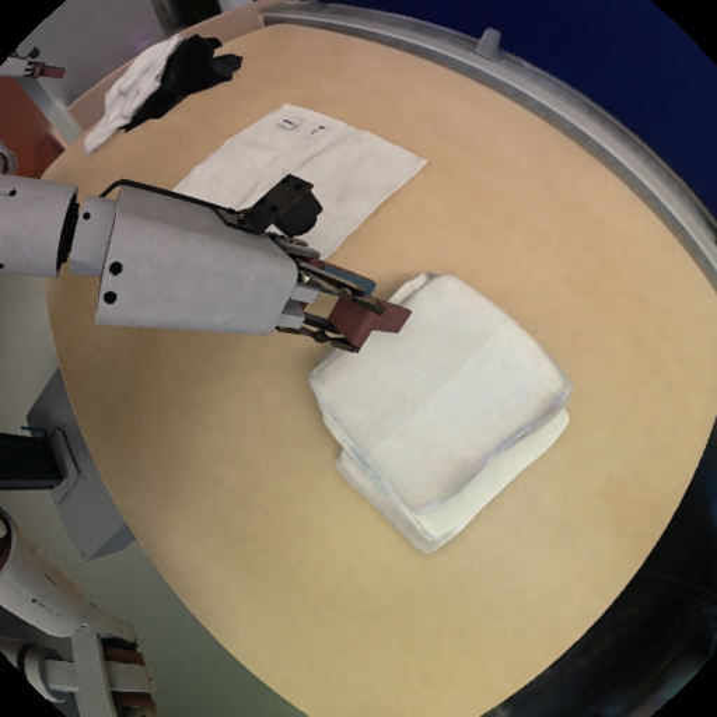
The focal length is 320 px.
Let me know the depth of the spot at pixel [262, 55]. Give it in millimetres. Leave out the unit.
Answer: 523
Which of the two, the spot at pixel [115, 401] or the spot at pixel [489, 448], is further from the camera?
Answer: spot at pixel [115, 401]
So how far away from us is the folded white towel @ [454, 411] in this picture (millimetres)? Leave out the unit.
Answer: 234
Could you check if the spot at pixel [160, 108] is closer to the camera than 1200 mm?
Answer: yes
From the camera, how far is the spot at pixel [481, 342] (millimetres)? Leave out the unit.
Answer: 243
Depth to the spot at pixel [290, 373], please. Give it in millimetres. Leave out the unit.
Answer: 308
